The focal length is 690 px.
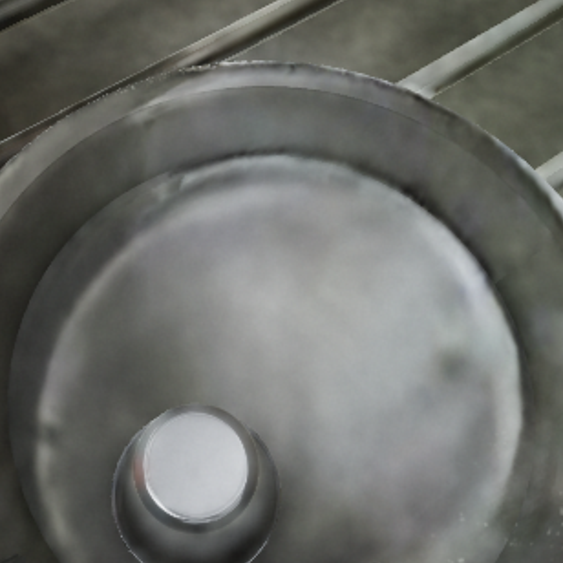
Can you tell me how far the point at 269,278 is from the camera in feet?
0.986

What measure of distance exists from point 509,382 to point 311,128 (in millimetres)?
137

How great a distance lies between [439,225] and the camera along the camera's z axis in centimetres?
31.9

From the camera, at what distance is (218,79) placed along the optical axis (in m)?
0.299

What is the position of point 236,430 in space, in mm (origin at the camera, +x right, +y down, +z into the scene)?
(-13, 44, 204)

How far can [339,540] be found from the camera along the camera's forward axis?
26.2 centimetres

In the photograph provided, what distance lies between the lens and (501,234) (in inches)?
11.89

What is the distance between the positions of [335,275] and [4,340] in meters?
0.141

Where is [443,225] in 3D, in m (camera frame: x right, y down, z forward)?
(0.072, -0.025, 0.319)

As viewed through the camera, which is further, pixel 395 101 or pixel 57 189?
pixel 395 101

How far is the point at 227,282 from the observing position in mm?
298

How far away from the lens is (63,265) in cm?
29.2

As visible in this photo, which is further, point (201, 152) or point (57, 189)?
point (201, 152)

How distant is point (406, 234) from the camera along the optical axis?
0.317m

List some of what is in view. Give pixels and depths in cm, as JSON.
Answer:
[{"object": "small steel cup", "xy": [167, 516], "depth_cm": 19.3}]

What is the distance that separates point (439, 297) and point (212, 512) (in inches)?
6.03

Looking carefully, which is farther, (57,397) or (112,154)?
(112,154)

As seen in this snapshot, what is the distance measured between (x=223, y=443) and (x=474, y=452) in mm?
123
